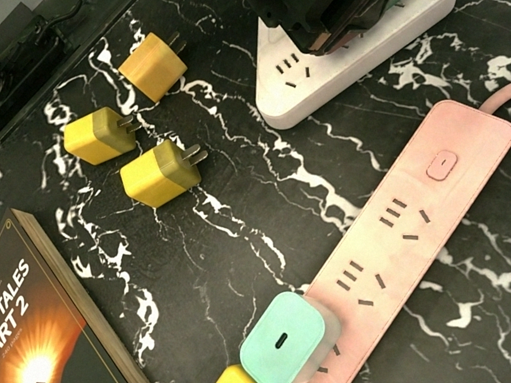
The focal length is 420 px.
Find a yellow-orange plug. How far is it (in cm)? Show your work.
Position in the image: (144, 68)
Opposite edges: (140, 44), (179, 78)
Span in the image = sqrt((179 - 140)**2 + (78 - 44)**2) = 52 px
Real span ~ 4.3 cm
Distance from the camera = focal length * real span / span in the image = 420 * 4.3 / 52 = 34.7 cm
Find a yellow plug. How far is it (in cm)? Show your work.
Position in the image: (86, 138)
Opposite edges: (66, 150), (131, 123)
Span in the image = sqrt((131 - 66)**2 + (150 - 123)**2) = 70 px
Real span ~ 5.9 cm
Distance from the camera = focal length * real span / span in the image = 420 * 5.9 / 70 = 35.4 cm
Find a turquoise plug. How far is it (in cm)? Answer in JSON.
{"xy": [286, 349], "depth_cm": 18.8}
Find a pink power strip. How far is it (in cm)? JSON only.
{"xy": [459, 134], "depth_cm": 22.9}
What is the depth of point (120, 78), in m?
0.41
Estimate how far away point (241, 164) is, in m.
0.31
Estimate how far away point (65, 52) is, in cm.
46.3
